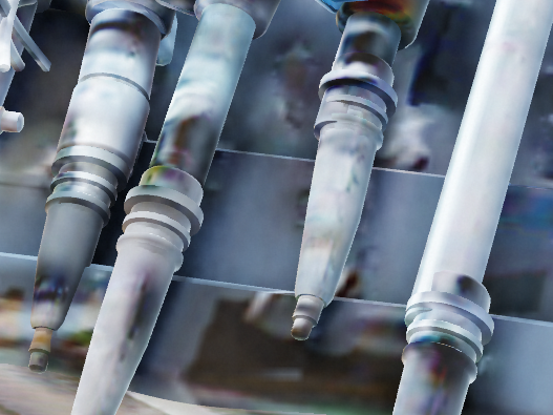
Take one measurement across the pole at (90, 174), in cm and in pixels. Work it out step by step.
Physical size ≈ 1.8 cm
Endpoints: (51, 166), (127, 182)
Size in the image = √((127 − 51)² + (182 − 166)²) = 78 px
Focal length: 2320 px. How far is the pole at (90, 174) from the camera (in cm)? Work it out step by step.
Distance from the camera = focal length × physical size / size in the image = 2320 × 1.8 / 78 = 53.5 cm
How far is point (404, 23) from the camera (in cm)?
55.3
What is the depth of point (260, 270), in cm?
54.1
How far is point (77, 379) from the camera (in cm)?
52.5
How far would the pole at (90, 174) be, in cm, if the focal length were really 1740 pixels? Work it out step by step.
Distance from the camera = focal length × physical size / size in the image = 1740 × 1.8 / 78 = 40.2 cm
